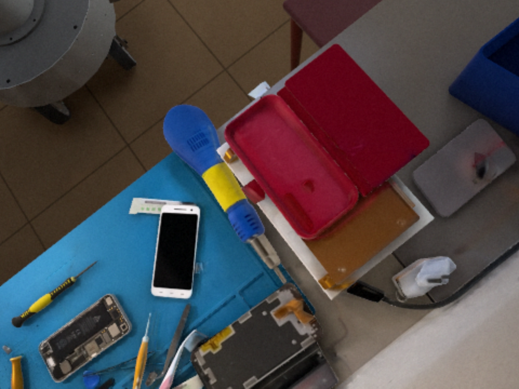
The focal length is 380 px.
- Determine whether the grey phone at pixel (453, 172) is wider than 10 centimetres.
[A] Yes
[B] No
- [B] No
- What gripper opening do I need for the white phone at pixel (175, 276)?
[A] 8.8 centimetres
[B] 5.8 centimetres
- [B] 5.8 centimetres
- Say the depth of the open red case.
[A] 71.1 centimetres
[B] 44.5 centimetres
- [B] 44.5 centimetres
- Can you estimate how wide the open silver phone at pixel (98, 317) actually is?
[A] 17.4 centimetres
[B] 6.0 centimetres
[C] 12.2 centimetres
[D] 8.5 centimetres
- [B] 6.0 centimetres
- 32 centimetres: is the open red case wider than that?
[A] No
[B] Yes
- [A] No
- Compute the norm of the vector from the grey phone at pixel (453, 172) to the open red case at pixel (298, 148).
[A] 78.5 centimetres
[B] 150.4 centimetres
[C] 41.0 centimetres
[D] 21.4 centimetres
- [D] 21.4 centimetres
